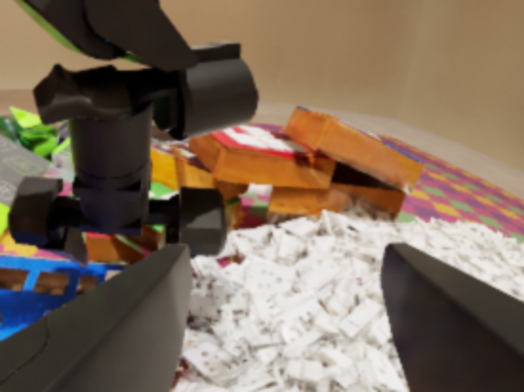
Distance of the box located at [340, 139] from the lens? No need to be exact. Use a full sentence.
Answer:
From where the picture was taken, the box located at [340, 139] is about 47 centimetres away.
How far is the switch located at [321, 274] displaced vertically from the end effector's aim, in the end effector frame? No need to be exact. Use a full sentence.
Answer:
Seen from the wrist camera, the switch located at [321, 274] sits off the gripper axis vertically, at 19 centimetres down.
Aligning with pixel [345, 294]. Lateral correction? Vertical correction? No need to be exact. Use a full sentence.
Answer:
To point right at pixel [345, 294], I need to shift 8 centimetres to the right and 20 centimetres down.
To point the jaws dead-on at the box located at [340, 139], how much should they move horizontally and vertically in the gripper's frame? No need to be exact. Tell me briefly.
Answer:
You'd move 10 centimetres to the right and 6 centimetres down.
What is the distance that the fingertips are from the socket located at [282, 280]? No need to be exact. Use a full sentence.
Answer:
The separation between the fingertips and the socket located at [282, 280] measures 34 centimetres.
